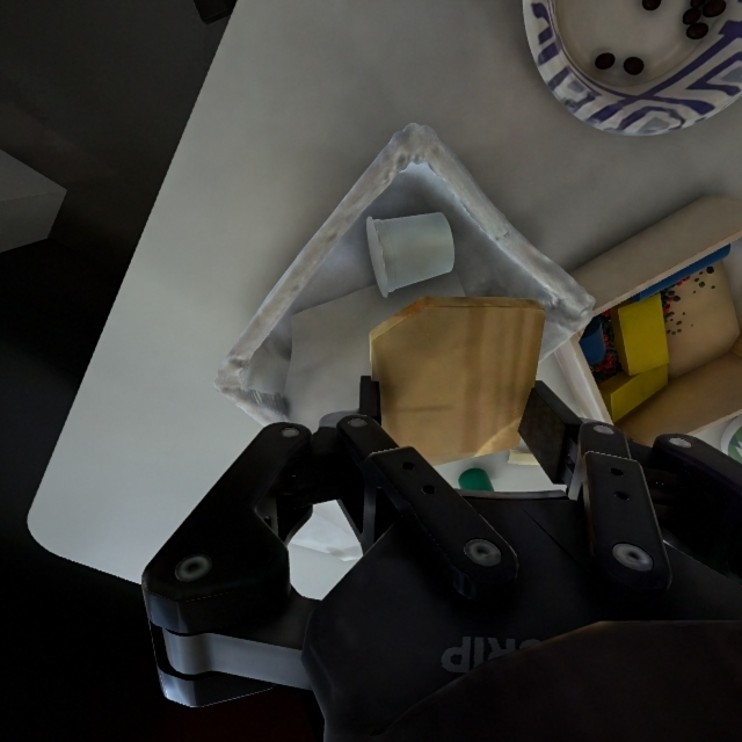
The distance from the fingertips to the whitish container is 120 mm.
